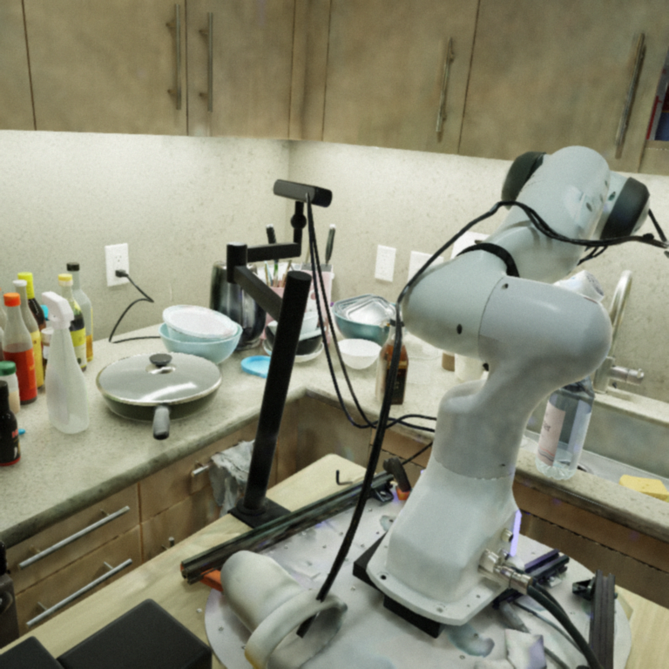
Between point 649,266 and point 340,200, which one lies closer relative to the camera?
point 649,266

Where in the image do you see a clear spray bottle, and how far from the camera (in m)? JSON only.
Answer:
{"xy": [66, 405], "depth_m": 1.140}

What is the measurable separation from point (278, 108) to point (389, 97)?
1.012 feet

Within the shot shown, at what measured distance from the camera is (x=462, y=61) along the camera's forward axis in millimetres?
1354

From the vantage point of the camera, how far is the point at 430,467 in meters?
0.762

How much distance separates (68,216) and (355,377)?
2.816 ft

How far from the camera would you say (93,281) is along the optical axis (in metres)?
1.587

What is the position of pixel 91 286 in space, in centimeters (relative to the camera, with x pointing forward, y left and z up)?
(158.6, 67.2, 13.4)

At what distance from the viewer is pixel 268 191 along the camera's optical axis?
2067mm

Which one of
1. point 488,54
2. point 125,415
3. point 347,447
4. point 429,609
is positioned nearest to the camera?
point 429,609

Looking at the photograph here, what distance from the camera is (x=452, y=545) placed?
27.27 inches

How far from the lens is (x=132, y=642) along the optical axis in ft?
1.999

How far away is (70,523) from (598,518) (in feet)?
3.301

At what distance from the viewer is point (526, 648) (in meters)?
0.668

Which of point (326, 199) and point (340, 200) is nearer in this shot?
point (326, 199)

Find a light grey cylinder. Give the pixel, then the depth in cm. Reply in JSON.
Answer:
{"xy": [244, 583], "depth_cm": 67.8}

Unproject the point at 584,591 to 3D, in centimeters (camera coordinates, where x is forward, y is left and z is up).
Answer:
(76.8, -33.6, -34.6)

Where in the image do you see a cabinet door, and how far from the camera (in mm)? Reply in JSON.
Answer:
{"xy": [250, 93], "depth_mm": 1470}

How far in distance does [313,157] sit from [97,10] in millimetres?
1016

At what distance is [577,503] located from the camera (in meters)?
1.111
